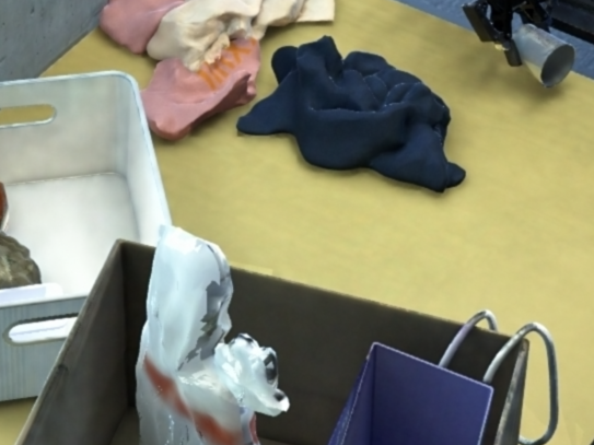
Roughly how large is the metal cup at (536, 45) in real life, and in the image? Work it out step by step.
Actual size ~ 9.0 cm
Opposite edges: (518, 28), (567, 75)
Size in the image = sqrt((567 - 518)**2 + (75 - 28)**2) = 68 px
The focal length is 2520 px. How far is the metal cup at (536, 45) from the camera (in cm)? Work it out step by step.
Distance from the camera = focal length * actual size / size in the image = 2520 * 9.0 / 68 = 333.5 cm
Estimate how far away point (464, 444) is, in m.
2.641
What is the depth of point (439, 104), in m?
3.193
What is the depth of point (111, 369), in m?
2.731
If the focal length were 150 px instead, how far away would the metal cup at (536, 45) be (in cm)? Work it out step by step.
Distance from the camera = focal length * actual size / size in the image = 150 * 9.0 / 68 = 19.9 cm
